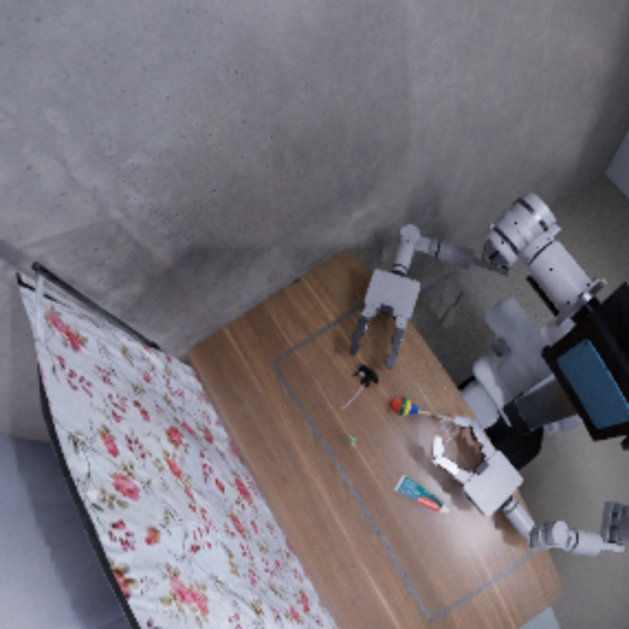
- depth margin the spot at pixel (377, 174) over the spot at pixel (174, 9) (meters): 0.722
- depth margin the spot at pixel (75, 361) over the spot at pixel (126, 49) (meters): 0.134
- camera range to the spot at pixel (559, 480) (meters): 1.820
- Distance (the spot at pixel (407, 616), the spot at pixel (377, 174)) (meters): 1.424
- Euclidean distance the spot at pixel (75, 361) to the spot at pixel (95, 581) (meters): 0.966
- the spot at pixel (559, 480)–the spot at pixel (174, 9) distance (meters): 2.500
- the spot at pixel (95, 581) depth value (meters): 1.014
